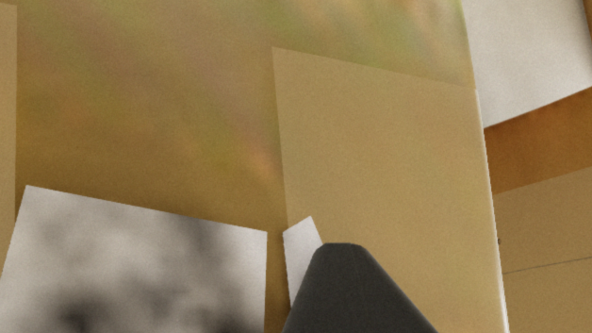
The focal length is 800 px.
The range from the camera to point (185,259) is 7.9 cm.
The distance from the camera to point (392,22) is 10.7 cm.
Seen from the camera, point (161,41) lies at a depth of 8.5 cm.
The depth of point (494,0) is 37.0 cm.
